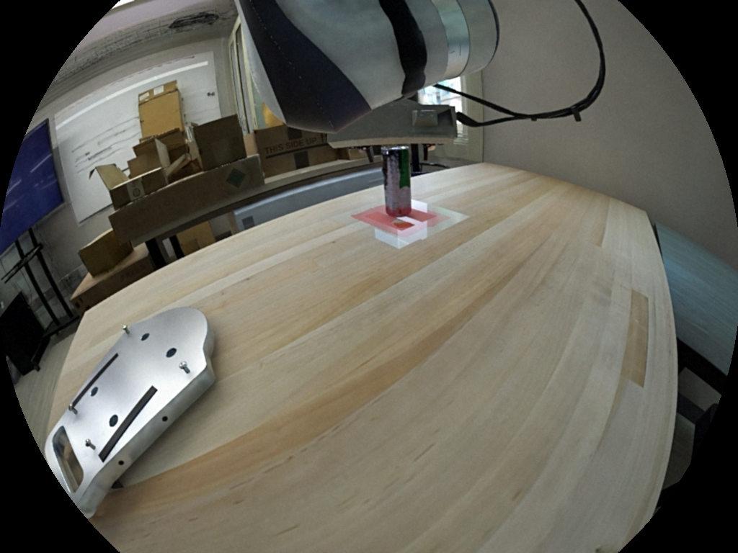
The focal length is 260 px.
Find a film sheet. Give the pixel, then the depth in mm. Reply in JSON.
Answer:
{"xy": [363, 219], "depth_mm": 496}

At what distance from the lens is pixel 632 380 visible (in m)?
0.137

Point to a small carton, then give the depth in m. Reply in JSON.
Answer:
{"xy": [146, 181], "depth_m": 0.707}

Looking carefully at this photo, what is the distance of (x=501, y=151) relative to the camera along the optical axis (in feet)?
3.086

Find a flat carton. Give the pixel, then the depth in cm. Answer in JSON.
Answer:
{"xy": [194, 198], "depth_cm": 83.1}

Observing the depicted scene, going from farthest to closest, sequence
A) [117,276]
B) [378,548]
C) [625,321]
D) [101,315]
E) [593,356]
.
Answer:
[117,276] → [101,315] → [625,321] → [593,356] → [378,548]

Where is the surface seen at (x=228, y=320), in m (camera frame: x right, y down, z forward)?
(-0.171, 0.054, 0.276)

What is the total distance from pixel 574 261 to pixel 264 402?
1.459 feet

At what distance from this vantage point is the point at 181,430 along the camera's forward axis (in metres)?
0.154

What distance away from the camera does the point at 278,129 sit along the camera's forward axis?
1.073m

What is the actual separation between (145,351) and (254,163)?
0.936 metres

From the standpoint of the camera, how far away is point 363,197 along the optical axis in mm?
626

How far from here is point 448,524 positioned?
0.319 ft

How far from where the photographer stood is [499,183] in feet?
2.277

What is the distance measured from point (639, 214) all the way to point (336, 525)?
3.402ft

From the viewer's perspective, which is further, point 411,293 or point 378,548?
point 411,293

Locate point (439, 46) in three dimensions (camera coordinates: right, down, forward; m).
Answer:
(0.041, -0.135, 0.103)

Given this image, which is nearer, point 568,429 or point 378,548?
point 378,548

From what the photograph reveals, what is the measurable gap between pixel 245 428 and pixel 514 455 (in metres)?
0.203

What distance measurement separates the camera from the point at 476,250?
358 mm
